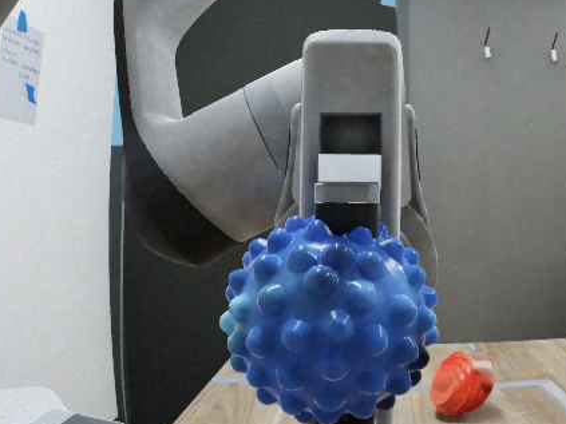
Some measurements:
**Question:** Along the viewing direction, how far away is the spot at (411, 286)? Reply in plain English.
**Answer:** Looks like 0.13m.

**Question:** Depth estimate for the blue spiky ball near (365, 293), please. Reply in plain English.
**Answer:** Looks like 0.12m.

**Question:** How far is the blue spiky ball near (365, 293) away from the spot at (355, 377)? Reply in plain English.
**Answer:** Roughly 0.02m.

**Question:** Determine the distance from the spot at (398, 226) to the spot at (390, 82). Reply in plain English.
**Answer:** I get 0.05m.

